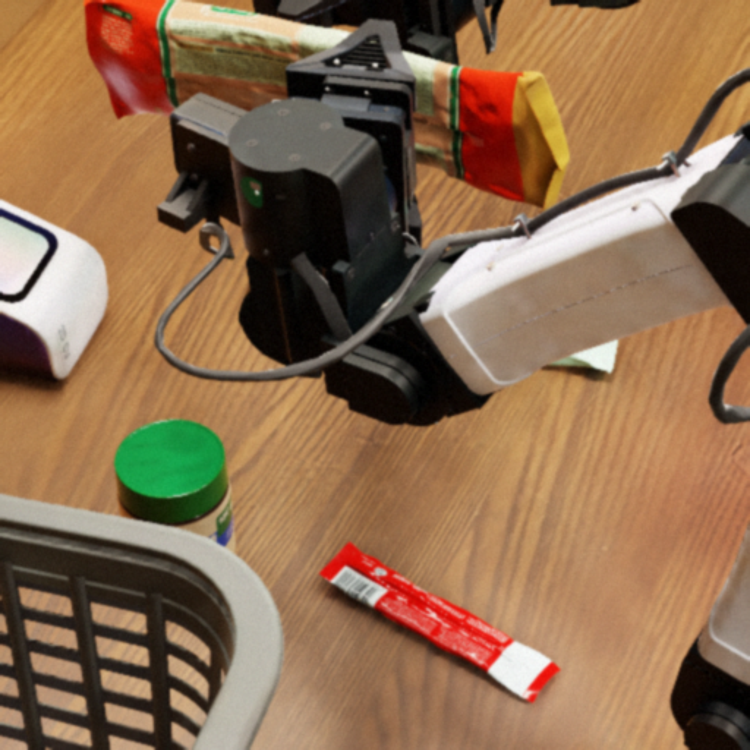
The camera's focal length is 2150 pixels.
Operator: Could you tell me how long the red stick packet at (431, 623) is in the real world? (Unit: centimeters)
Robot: 15.2 cm
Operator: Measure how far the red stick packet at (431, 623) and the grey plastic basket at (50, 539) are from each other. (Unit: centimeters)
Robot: 35.4 cm
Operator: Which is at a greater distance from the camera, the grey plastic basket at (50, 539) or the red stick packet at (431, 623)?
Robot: the red stick packet
